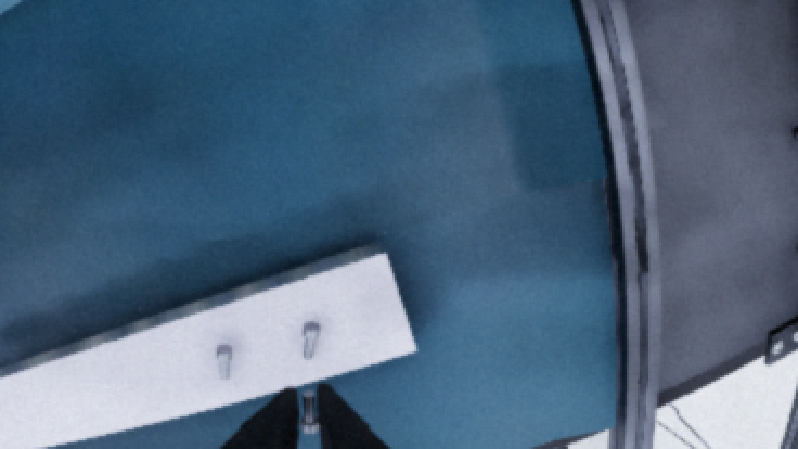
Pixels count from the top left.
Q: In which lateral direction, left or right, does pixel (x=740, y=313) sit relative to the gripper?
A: Right.
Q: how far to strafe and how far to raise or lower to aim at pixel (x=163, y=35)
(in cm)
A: 5.6 centimetres left / 12.7 centimetres up.
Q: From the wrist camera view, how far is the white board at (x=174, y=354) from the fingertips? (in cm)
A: 6.7 centimetres.
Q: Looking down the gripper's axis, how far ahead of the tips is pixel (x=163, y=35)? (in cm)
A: 4.7 centimetres.
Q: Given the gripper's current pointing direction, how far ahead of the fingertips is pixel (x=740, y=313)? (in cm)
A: 5.2 centimetres.
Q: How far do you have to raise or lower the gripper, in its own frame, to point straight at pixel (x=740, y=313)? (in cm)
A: 0.5 centimetres up.
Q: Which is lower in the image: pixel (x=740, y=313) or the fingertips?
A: The fingertips.
